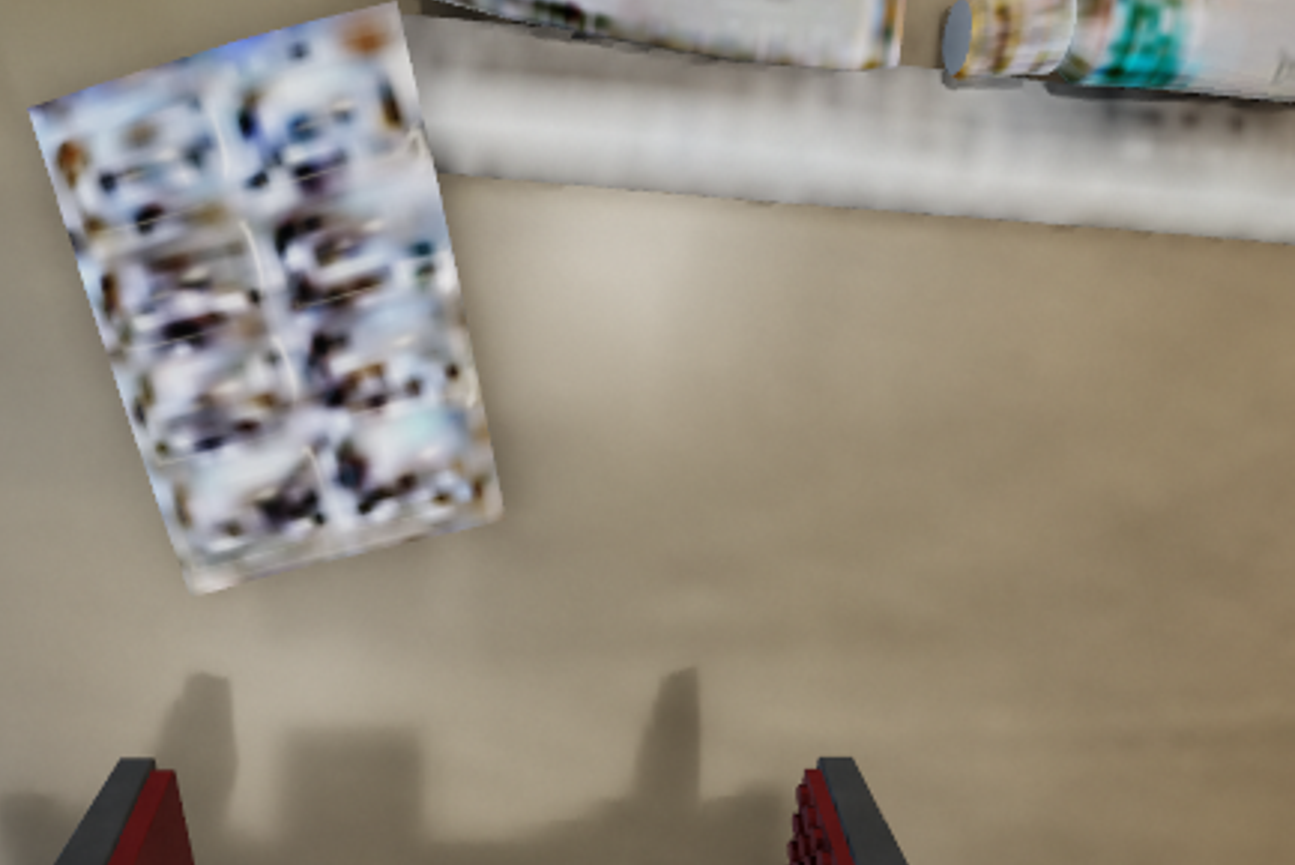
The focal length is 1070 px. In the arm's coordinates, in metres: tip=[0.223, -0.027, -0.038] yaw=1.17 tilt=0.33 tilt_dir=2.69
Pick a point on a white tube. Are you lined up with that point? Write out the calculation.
White tube: pixel (1152, 37)
Where the gripper would land: (495, 648)
Gap right in the picture ≈ 0.115 m
Gap up in the picture ≈ 0.114 m
Picture right, in the arm's axes = (cos(yaw), sin(yaw)) = (cos(1.17), sin(1.17)) = (0.390, 0.921)
Picture up, in the arm's axes = (-sin(yaw), cos(yaw)) = (-0.921, 0.390)
Move = gap right × picture right + gap up × picture up = 0.115 × (0.390, 0.921) + 0.114 × (-0.921, 0.390) = (-0.060, 0.150) m
Goal = tip + move = (0.223, -0.027) + (-0.060, 0.150) = (0.163, 0.123) m
Distance to move = √((-0.060)² + 0.150²) = 0.162 m
Lined up (within 0.02 m)? 0.162 ≥ 0.02, so no
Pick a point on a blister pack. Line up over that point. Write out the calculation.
Blister pack: pixel (261, 366)
Where the gripper would land: (495, 648)
Gap right in the picture ≈ -0.044 m
Gap up in the picture ≈ 0.057 m
Picture right, in the arm's axes = (cos(yaw), sin(yaw)) = (cos(1.17), sin(1.17)) = (0.390, 0.921)
Picture up, in the arm's axes = (-sin(yaw), cos(yaw)) = (-0.921, 0.390)
Move = gap right × picture right + gap up × picture up = -0.044 × (0.390, 0.921) + 0.057 × (-0.921, 0.390) = (-0.070, -0.018) m
Goal = tip + move = (0.223, -0.027) + (-0.070, -0.018) = (0.153, -0.045) m
Distance to move = √((-0.070)² + (-0.018)²) = 0.072 m
Lined up before moving (within 0.02 m)? 0.072 ≥ 0.02, so no
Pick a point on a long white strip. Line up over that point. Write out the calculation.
Long white strip: pixel (1155, 172)
Where the gripper would land: (495, 648)
Gap right in the picture ≈ 0.124 m
Gap up in the picture ≈ 0.094 m
Picture right, in the arm's axes = (cos(yaw), sin(yaw)) = (cos(1.17), sin(1.17)) = (0.390, 0.921)
Picture up, in the arm's axes = (-sin(yaw), cos(yaw)) = (-0.921, 0.390)
Move = gap right × picture right + gap up × picture up = 0.124 × (0.390, 0.921) + 0.094 × (-0.921, 0.390) = (-0.038, 0.151) m
Goal = tip + move = (0.223, -0.027) + (-0.038, 0.151) = (0.185, 0.124) m
Distance to move = √((-0.038)² + 0.151²) = 0.156 m
Lined up before moving (within 0.02 m)? 0.156 ≥ 0.02, so no
